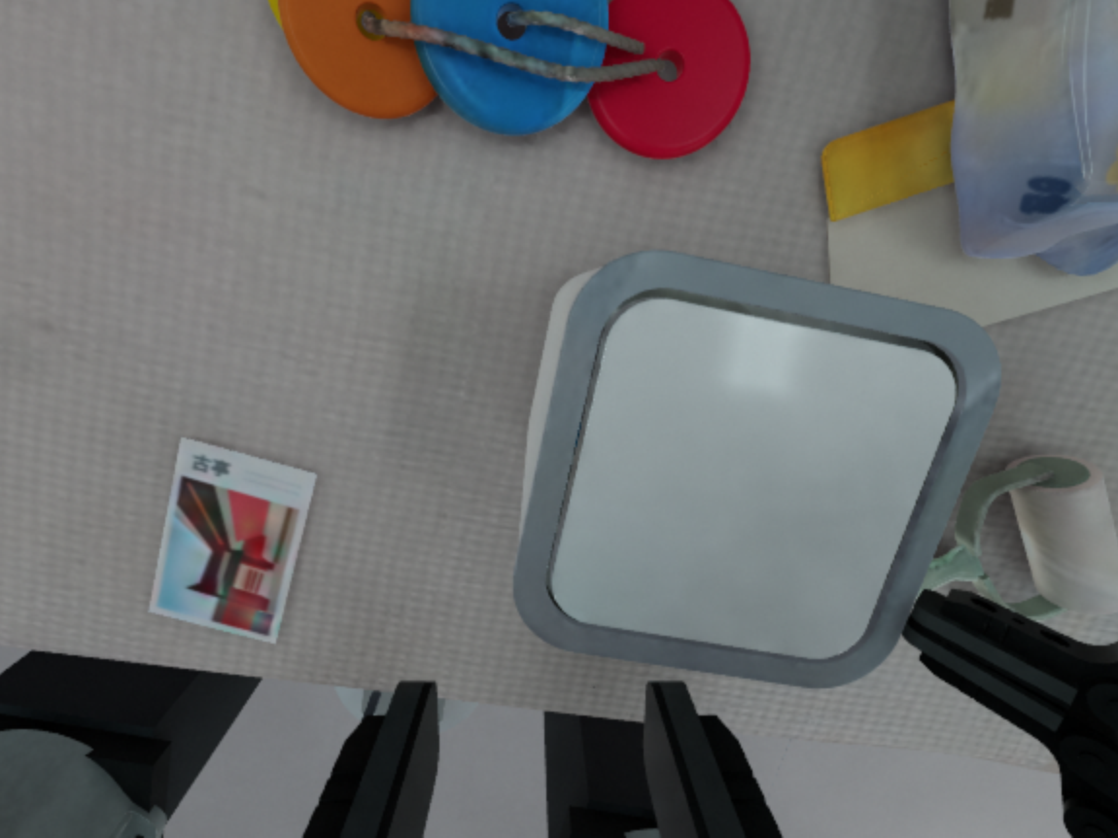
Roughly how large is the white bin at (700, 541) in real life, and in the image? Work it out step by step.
Actual span: about 14.5 cm
Edge pixels: (527, 432), (948, 518)
Apparent span = sqrt((948 - 527)^2 + (518 - 432)^2) = 430 px
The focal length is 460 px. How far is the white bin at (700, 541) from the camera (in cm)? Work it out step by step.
Distance from the camera = focal length * actual span / apparent span = 460 * 14.5 / 430 = 15.5 cm
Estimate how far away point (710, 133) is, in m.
0.27
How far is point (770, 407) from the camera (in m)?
0.14
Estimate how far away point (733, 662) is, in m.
0.16
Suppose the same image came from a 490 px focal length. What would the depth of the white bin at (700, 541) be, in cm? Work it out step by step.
Distance from the camera = focal length * actual span / apparent span = 490 * 14.5 / 430 = 16.5 cm
